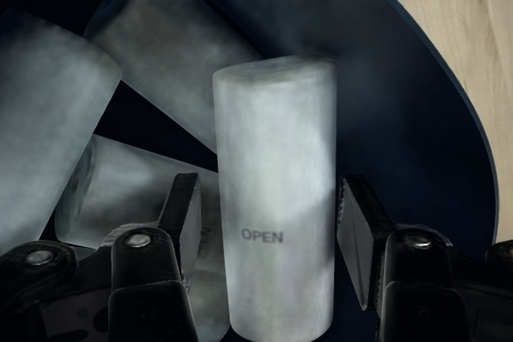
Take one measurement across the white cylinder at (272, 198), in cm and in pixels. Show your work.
Actual size ≈ 3.2 cm
Edge pixels: (220, 198), (335, 198)
Apparent size = 335 − 220 = 115 px
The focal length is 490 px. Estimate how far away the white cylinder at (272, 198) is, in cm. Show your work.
Depth = focal length × actual size ÷ apparent size = 490 × 3.2 ÷ 115 = 13.6 cm
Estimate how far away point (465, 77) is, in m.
0.229
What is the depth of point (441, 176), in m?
0.127
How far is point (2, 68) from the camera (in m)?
0.117
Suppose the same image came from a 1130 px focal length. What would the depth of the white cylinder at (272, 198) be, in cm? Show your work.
Depth = focal length × actual size ÷ apparent size = 1130 × 3.2 ÷ 115 = 31.4 cm
